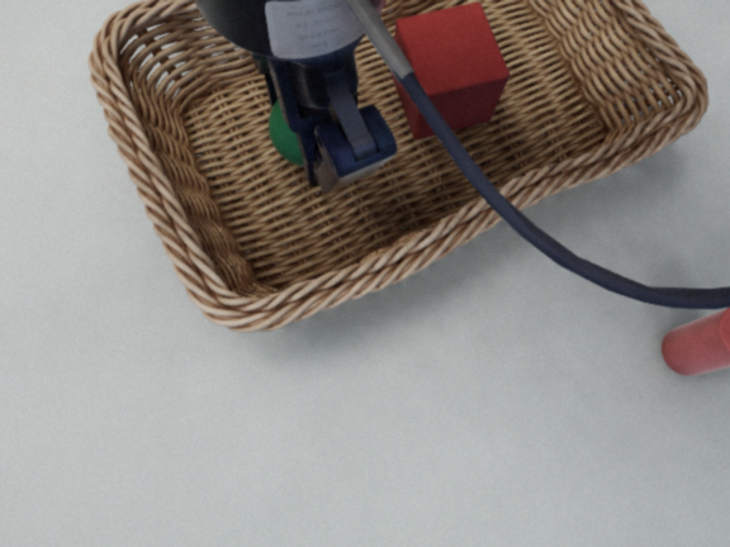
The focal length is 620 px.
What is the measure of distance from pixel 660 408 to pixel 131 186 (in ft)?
1.101

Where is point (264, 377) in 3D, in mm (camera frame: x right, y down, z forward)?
(-56, 58, 347)

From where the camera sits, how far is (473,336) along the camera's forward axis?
35.6 centimetres

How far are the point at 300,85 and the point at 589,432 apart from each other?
242mm

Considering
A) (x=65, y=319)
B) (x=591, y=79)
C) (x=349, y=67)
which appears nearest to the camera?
(x=349, y=67)

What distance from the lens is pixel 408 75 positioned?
18.5cm

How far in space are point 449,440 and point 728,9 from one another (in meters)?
0.358

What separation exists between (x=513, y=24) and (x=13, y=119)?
0.319 meters

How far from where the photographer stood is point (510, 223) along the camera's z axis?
17.9 cm

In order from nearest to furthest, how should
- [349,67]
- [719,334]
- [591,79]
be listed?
[349,67]
[719,334]
[591,79]

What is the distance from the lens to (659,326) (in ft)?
1.183

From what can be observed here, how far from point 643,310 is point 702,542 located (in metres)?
0.129

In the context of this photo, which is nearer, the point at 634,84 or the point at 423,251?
the point at 423,251

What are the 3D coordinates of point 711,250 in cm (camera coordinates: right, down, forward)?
(21.5, -1.5, 37.5)

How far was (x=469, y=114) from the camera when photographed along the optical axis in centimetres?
35.8

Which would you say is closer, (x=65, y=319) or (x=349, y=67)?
(x=349, y=67)

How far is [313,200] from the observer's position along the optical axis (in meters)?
0.361

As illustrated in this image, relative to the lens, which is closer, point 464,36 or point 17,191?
point 464,36

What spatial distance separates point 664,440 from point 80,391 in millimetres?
324

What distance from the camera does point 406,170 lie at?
0.367 meters

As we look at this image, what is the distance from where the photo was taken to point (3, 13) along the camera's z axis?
1.338 ft

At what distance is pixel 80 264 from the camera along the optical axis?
36.2cm

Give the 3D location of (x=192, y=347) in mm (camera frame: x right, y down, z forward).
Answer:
(-96, 41, 350)
